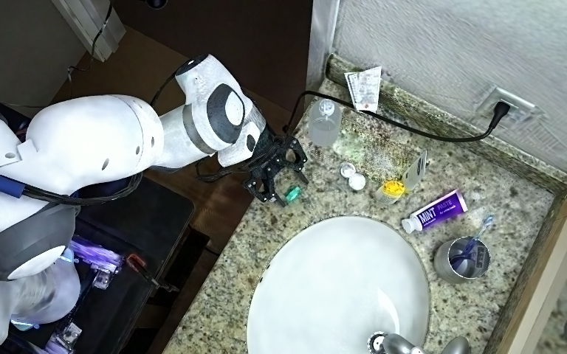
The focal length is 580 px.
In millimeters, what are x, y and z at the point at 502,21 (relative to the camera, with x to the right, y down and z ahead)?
(316, -226, 844)

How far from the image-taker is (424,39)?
0.993 m

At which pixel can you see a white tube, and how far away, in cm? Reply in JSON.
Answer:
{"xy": [416, 175], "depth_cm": 111.3}

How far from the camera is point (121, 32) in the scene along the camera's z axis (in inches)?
89.63

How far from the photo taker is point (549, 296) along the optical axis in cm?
101.8

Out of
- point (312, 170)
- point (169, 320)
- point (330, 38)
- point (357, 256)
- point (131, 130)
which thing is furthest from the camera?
point (169, 320)

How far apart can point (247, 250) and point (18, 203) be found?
623mm

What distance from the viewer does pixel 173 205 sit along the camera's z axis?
52.61 inches

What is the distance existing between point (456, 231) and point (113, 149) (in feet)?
2.545

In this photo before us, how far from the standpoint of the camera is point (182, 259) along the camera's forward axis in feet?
6.635

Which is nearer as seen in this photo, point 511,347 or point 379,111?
point 511,347

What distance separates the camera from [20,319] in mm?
1173

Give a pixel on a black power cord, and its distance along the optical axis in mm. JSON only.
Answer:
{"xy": [503, 110], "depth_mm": 1015}

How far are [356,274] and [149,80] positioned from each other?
4.272 feet

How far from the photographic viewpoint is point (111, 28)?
2198 millimetres

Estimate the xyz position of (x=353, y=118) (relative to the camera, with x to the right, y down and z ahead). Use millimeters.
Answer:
(151, -127, 1265)

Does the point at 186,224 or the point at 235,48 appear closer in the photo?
the point at 186,224

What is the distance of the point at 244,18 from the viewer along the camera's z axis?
232.2cm

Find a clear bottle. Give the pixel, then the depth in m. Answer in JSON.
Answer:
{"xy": [320, 132], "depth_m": 1.157}

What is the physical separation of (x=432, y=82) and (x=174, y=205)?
628 millimetres
